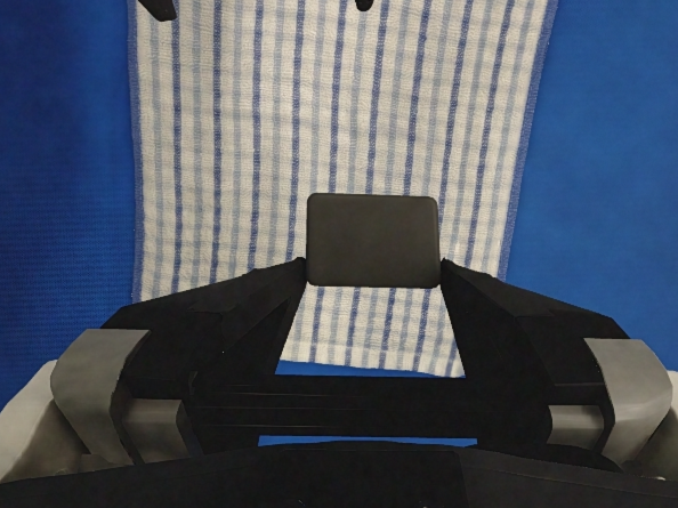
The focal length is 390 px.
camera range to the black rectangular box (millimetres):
156
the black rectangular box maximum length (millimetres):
54
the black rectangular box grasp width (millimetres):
37
